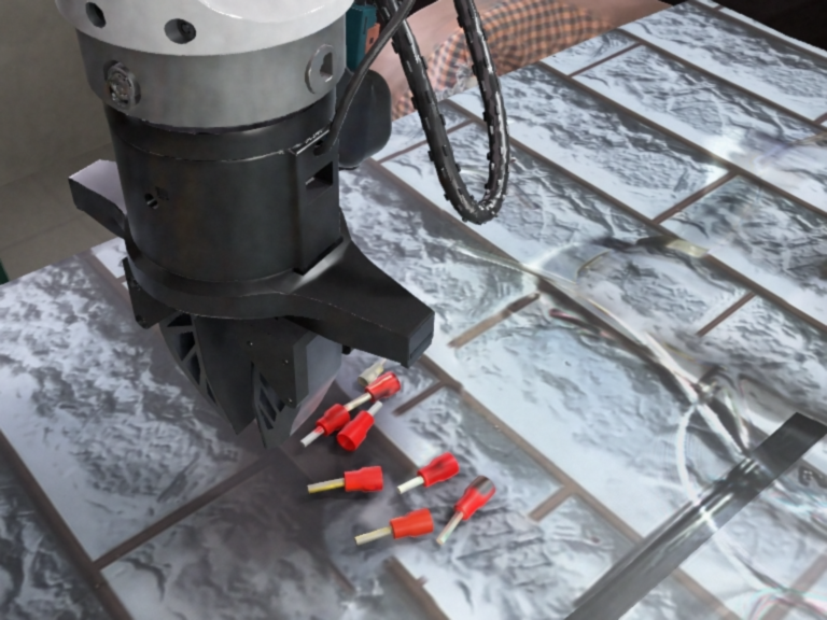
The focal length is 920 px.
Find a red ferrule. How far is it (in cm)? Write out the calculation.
Position in the image: (358, 425)
Endpoints: (342, 446), (380, 401)
Apparent size = sqrt((380 - 342)^2 + (446 - 401)^2) = 59 px
Actual size: about 2.8 cm
Depth = focal length * actual size / apparent size = 920 * 2.8 / 59 = 43.7 cm
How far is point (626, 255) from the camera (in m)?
0.532
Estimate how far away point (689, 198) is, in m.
0.576
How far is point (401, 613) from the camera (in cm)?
36.3
